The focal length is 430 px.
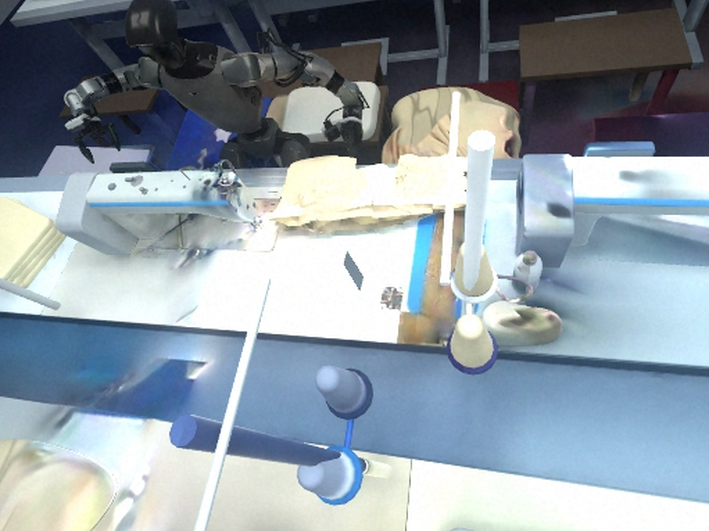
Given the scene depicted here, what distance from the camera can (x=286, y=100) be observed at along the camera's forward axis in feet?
6.308

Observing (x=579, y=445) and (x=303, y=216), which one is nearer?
(x=579, y=445)

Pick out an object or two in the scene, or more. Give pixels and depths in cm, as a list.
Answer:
- cream cloth garment [353, 207]: 109.6 cm
- thread stand [472, 265]: 60.3 cm
- white machine [151, 203]: 111.9 cm

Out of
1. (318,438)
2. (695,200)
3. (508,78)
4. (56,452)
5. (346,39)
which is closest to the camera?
(695,200)

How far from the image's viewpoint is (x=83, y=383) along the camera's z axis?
1242 mm

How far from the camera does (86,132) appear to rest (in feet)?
4.137

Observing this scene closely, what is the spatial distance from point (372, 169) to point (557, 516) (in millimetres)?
890

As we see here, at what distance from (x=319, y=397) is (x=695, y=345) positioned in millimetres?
800

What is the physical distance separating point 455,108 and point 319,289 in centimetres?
74.9

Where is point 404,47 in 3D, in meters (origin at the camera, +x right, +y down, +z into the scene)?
(0.306, -1.331, 2.547)

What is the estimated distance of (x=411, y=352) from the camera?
103.8 cm

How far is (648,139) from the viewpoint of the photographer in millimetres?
1398

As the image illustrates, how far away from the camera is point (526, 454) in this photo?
88.9 cm

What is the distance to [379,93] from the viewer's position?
1792mm

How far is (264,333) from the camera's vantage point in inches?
43.67

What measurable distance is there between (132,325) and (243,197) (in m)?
0.502

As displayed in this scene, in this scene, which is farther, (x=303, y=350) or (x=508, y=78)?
(x=508, y=78)

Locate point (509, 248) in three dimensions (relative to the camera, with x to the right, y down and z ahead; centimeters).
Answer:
(37.6, -4.2, 102.7)
